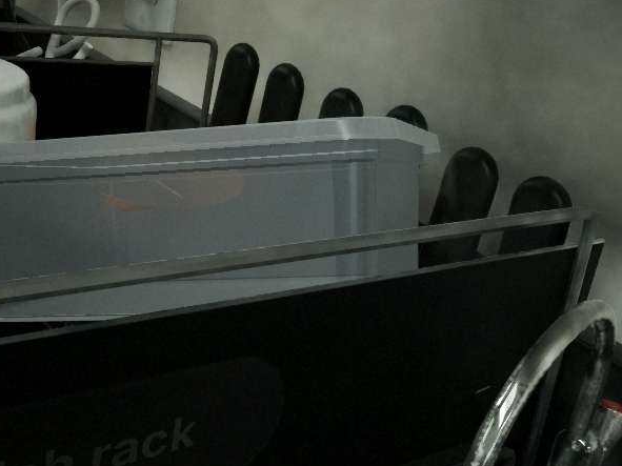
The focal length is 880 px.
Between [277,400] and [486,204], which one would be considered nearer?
[277,400]

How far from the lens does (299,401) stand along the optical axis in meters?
0.26

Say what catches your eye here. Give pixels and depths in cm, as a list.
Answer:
- white looped cord (64,11): 61.4 cm

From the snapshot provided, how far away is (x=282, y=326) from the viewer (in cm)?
24.6

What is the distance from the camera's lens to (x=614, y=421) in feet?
1.08

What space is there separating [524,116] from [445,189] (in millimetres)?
54

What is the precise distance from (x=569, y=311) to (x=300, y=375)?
79 millimetres

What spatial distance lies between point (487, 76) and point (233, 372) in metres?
0.23

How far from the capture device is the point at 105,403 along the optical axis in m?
0.22

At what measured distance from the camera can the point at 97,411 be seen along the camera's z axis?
21.7cm

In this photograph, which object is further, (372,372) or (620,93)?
(620,93)

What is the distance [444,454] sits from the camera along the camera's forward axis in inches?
12.72

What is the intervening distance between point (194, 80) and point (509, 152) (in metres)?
0.28

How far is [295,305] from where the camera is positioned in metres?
0.24

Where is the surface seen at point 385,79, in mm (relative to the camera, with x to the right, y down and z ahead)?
(40, -82, 469)

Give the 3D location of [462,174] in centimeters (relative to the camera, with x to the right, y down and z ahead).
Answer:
(6.5, -2.5, 37.6)

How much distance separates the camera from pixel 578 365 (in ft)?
1.21

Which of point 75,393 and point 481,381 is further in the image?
point 481,381
